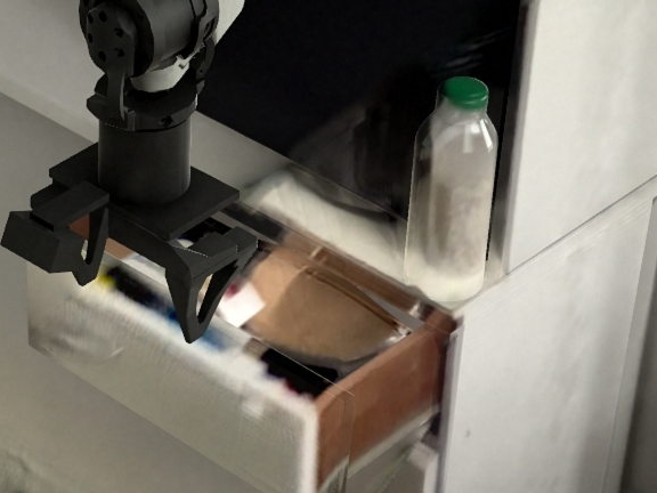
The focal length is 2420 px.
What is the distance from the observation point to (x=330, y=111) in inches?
93.16

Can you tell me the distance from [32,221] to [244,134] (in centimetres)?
103.0

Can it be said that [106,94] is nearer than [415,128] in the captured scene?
Yes

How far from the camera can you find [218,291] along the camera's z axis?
153.0 cm

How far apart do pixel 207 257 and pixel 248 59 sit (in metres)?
0.96

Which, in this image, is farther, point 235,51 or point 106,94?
point 235,51

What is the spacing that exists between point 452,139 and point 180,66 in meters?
0.74

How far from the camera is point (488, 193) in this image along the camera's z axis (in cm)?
222.1

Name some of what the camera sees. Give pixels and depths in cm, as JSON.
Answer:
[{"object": "bottle", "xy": [462, 134], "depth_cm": 217.8}]

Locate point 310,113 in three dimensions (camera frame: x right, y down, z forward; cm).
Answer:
(-1.7, -13.1, 238.6)

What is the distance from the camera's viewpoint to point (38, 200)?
153.6cm

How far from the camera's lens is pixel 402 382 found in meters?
2.27

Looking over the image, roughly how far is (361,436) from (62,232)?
850 millimetres

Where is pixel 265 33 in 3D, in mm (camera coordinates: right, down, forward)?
(-62, -209, 2383)

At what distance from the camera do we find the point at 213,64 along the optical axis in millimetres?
2454

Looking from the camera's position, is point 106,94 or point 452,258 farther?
point 452,258

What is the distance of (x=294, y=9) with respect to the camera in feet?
7.68

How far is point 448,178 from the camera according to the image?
2192 millimetres
